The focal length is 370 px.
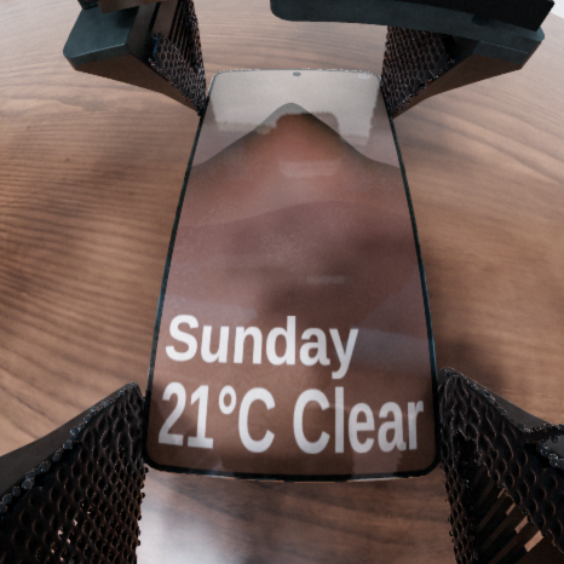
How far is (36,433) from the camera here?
0.116 metres

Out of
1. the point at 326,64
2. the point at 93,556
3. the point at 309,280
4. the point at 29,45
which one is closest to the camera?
the point at 93,556

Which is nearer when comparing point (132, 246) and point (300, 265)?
point (300, 265)

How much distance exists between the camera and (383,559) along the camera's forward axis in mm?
98

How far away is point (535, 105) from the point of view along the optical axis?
0.197 m

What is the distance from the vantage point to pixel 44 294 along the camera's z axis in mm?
141

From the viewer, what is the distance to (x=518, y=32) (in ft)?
0.207

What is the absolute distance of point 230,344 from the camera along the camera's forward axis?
0.312 feet

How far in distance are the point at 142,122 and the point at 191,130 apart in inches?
1.29

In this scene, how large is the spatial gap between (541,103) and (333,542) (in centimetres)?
29.4

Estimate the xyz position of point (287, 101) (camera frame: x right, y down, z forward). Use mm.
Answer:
(2, -74, 138)

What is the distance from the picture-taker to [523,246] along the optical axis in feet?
0.487

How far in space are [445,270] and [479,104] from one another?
0.431ft

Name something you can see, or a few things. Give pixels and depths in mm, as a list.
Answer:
- phone [317, 272]: 103 mm

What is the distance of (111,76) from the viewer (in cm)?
8.8

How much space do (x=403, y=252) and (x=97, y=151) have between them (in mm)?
166

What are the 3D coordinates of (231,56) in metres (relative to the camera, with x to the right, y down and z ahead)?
(-0.033, -0.149, 0.210)

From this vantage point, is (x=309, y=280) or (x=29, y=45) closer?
(x=309, y=280)
